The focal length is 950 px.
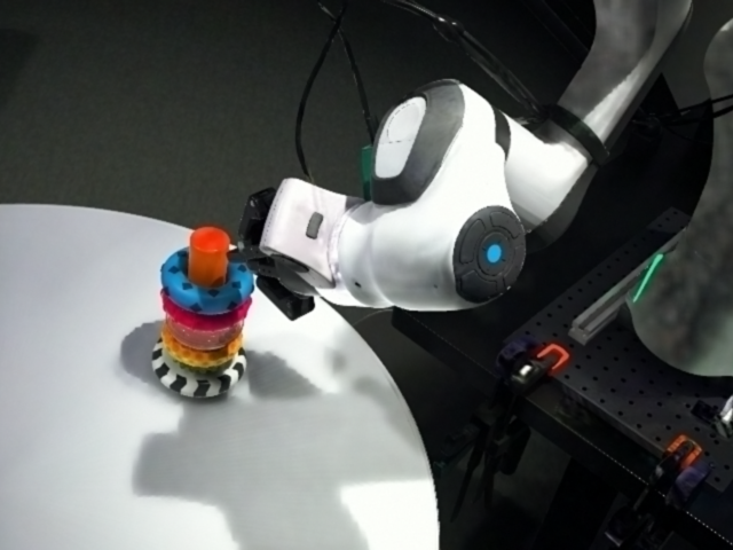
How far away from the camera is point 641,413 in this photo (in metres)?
1.111

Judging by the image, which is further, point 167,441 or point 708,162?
point 708,162

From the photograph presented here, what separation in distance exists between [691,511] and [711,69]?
476 millimetres

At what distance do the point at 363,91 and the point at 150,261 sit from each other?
494 mm

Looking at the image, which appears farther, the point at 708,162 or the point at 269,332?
the point at 708,162

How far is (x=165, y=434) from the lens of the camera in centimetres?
101.9

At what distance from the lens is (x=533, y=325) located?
1.200 m

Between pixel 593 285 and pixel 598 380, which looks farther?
pixel 593 285

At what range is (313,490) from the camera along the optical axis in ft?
3.249

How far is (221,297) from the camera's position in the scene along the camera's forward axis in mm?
973

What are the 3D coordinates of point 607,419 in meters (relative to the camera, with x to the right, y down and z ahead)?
(0.282, 0.170, 1.106)

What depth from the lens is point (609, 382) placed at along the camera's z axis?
1143 mm

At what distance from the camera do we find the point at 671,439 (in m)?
1.086

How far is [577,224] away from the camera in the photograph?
1410 millimetres

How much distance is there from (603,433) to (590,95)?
0.481 meters

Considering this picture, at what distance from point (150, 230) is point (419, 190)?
65.5 centimetres

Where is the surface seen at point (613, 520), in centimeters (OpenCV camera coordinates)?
(27.9, 27.8, 106.9)
